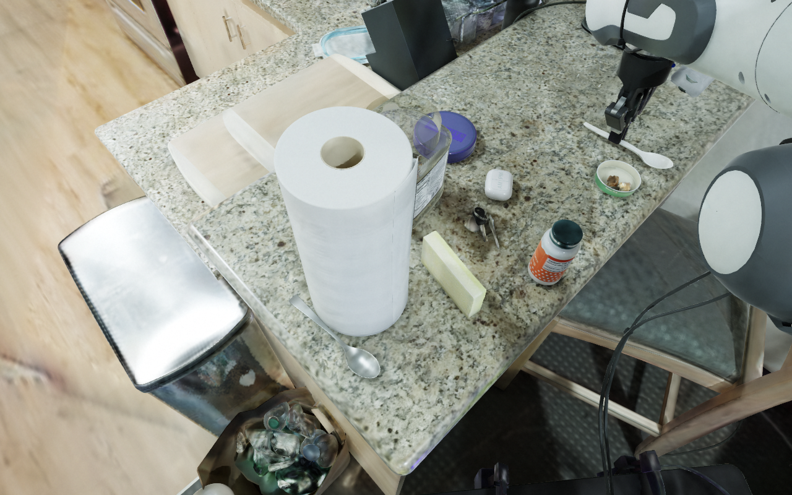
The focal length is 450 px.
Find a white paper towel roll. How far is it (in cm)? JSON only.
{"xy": [337, 181], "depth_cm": 39.9}
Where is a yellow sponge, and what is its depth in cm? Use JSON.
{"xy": [435, 252], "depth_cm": 61.4}
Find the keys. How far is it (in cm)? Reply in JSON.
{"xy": [475, 223], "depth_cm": 72.0}
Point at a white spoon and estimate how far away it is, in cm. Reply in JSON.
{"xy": [659, 161], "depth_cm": 78.9}
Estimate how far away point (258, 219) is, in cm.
72.0
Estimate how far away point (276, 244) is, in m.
0.695
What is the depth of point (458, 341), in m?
0.615
